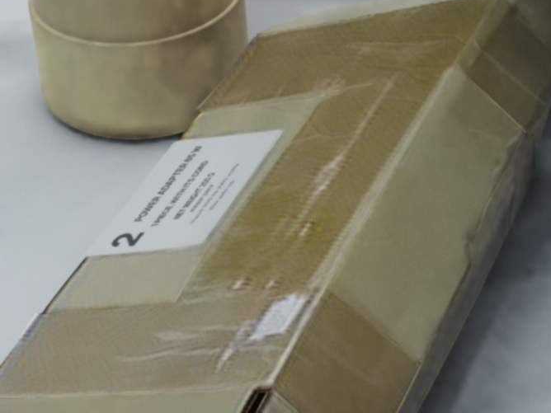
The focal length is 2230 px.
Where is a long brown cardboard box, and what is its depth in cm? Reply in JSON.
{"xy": [240, 296], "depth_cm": 75.2}
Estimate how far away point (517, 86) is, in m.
0.860
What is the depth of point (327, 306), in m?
0.731
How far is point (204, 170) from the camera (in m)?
0.846
